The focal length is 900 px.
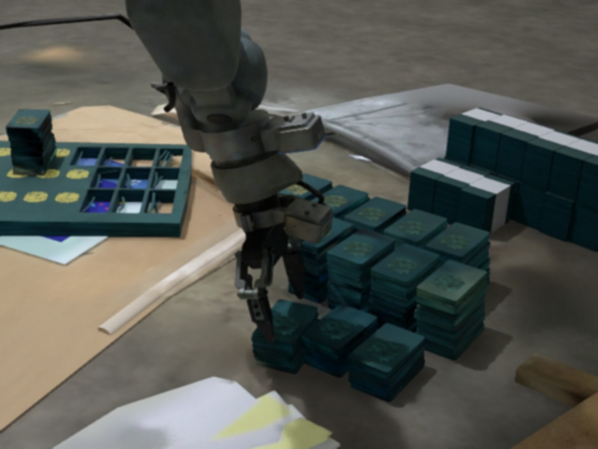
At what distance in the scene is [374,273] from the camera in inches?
42.38

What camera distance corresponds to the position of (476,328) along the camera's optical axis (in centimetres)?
109.4

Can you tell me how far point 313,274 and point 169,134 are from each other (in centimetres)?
64.9

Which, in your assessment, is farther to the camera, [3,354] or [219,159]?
[3,354]

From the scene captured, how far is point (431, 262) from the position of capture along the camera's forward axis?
110.1 cm

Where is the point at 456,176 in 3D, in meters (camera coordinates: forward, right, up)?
(1.388, 0.242, 0.074)

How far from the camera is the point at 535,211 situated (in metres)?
1.370

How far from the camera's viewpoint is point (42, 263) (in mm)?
1225

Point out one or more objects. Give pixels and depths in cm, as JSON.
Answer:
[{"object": "dark teal block", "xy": [542, 155], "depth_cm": 133.4}]

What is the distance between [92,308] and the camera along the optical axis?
1.125 m

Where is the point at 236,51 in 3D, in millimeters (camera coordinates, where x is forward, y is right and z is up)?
(835, -57, 159)

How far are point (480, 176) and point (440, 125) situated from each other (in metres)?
0.338

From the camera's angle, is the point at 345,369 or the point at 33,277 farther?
the point at 33,277

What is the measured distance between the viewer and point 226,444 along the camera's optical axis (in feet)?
2.947

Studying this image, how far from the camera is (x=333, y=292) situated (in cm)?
113.1

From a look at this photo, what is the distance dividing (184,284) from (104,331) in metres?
0.144

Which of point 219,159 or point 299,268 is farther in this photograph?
point 299,268

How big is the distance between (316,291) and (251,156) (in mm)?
266
